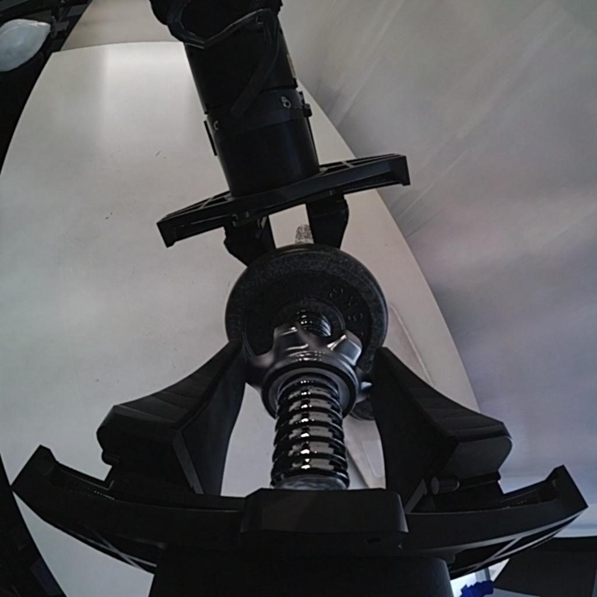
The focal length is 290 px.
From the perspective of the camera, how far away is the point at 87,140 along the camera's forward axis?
37.2cm

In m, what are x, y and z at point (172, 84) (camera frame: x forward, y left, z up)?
(0.510, 0.291, 0.495)

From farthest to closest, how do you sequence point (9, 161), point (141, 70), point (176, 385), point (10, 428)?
point (141, 70) > point (9, 161) > point (10, 428) > point (176, 385)

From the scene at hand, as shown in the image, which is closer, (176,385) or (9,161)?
(176,385)

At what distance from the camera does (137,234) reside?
0.357 m

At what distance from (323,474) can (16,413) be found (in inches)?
14.51

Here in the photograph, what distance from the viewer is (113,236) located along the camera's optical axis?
0.340 metres

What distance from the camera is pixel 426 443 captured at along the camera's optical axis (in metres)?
0.063

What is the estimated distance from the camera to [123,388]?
0.281 m

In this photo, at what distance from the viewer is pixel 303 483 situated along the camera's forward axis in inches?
2.76

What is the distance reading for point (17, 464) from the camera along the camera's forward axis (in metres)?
0.184

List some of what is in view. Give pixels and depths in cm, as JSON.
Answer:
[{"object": "silver star nut", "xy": [343, 355], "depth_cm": 11.0}]

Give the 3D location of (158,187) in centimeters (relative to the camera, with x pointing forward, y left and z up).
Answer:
(39.7, 21.7, 17.2)

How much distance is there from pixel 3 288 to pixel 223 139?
1.207ft

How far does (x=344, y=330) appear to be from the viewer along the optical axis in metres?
0.115

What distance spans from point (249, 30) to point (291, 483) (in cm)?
18.7

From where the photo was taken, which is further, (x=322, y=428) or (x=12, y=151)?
(x=12, y=151)
